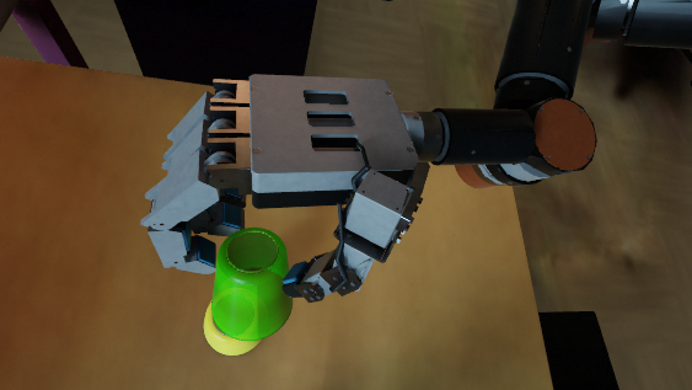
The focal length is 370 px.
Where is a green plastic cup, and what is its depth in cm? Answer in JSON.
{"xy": [259, 290], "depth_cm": 29.8}
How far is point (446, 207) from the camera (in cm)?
60.6
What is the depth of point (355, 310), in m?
0.502
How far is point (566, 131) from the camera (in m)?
0.322
